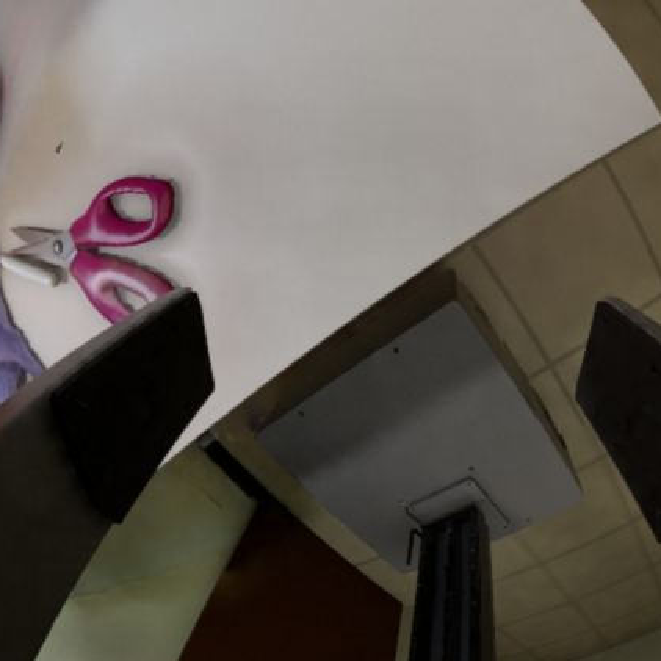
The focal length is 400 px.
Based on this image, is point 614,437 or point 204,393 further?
point 204,393

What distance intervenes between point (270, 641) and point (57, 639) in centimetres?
65.2

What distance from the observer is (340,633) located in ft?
3.78

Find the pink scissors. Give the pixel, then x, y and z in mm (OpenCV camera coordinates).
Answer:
[96, 268], at (-127, -36, 191)

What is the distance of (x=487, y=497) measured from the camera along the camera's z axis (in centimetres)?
76.7

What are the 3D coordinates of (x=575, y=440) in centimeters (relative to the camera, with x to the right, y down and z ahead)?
(73.1, 32.2, 100.3)

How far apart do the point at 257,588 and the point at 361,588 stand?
52.5 cm

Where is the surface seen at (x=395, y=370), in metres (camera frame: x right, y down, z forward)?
(0.120, 0.074, 0.727)

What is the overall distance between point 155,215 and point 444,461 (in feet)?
2.47

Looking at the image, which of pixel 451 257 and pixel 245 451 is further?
pixel 245 451

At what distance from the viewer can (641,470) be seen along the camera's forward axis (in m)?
0.05

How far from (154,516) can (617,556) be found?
1.71 m

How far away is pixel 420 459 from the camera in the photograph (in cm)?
78.5

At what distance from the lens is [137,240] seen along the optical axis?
7.05 inches

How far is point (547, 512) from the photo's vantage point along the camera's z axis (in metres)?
0.75

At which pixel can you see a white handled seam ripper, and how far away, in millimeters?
[54, 278], 203 millimeters

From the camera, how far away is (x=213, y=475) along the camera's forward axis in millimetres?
1265

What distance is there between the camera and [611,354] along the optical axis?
6.0 centimetres

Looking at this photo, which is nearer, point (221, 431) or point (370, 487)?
point (370, 487)
